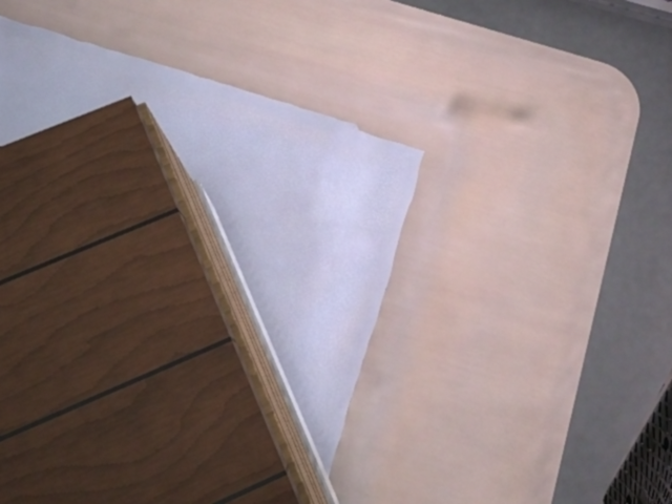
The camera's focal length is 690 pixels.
**Sideways adjustment for pixel (26, 186) (cm)? Digits only. Use signs: + is right.**
-7.5

**Sideways adjustment for pixel (600, 252) (cm)? Digits only. Positive means right.**
12.9

**find the forward offset of pixel (26, 186) from the fingertips along the gripper's axis
(Unit: cm) Digits only.**
4.1

